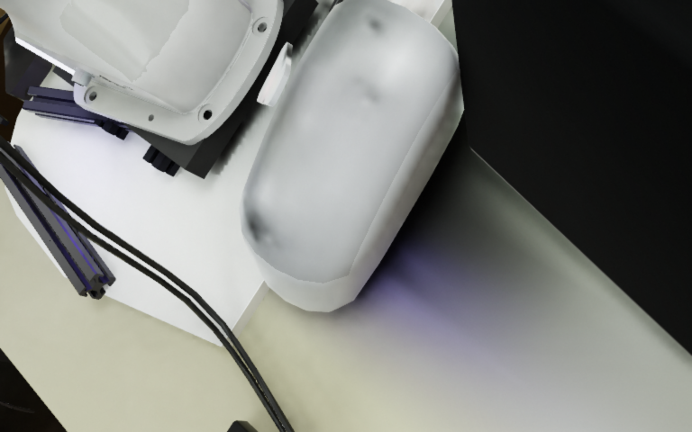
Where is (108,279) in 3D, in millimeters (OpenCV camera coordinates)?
(-205, 55, 664)

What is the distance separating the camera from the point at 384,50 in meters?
0.457

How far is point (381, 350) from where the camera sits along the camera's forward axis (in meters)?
0.553

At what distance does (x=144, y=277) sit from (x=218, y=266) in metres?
0.077

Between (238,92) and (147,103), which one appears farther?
(147,103)

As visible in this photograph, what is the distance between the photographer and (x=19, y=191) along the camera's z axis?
0.718m

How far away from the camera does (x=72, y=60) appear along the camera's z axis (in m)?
0.594

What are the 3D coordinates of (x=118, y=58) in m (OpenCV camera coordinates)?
(-0.168, -0.116, 0.566)

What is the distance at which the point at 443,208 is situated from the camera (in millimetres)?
559

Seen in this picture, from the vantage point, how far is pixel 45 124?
76.4 centimetres

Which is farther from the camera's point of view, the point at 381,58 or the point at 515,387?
the point at 515,387

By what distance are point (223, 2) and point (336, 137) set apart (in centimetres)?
18.2

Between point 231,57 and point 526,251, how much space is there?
269 millimetres

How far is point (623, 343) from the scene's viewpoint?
18.90 inches

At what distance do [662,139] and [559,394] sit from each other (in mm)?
201

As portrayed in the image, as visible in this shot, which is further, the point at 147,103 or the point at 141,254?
the point at 147,103

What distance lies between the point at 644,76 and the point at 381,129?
16.2 centimetres

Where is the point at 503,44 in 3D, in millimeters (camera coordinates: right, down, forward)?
(85, -93, 418)

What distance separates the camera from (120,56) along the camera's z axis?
1.853 ft

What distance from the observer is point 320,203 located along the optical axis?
47.5cm

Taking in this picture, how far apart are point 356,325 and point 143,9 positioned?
0.911 feet

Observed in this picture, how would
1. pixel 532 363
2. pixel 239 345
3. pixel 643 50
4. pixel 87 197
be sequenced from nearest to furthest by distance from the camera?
1. pixel 643 50
2. pixel 532 363
3. pixel 239 345
4. pixel 87 197

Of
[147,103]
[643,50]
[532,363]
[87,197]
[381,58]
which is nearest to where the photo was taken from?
[643,50]
